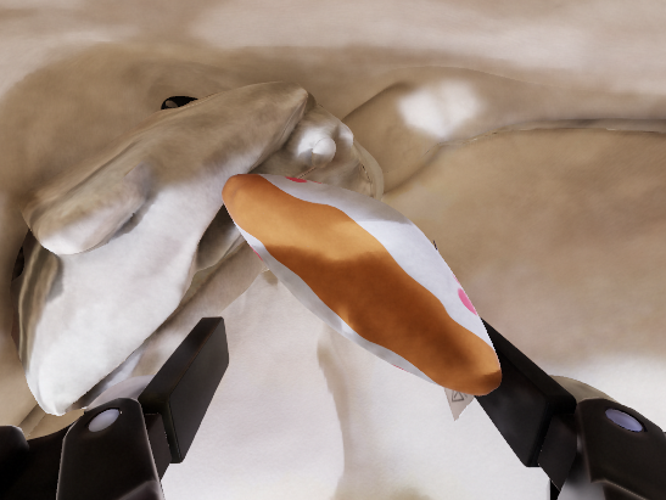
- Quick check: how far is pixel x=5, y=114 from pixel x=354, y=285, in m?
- About 0.110 meters, straight-line.
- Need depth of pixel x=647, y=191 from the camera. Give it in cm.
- It's about 12.1 centimeters away.
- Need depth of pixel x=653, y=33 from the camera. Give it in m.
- Close to 0.038 meters.
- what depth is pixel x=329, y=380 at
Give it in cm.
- Estimated at 18.0 centimeters.
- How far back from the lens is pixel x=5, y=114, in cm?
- It's 6.4 centimeters away.
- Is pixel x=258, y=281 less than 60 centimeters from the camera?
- Yes.
